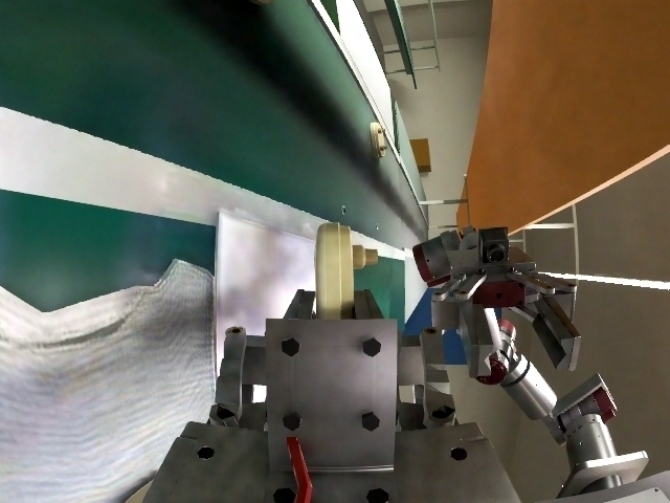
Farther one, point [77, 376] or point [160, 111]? Point [160, 111].
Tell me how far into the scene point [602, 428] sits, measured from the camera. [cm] 37 centimeters.
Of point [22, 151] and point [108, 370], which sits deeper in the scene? Point [108, 370].
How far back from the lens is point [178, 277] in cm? 19 centimeters.
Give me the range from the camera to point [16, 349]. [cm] 8 centimeters.
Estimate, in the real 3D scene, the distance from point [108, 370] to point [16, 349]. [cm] 6 centimeters.
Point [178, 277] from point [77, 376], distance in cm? 9 centimeters.
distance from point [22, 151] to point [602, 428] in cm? 84 centimeters.
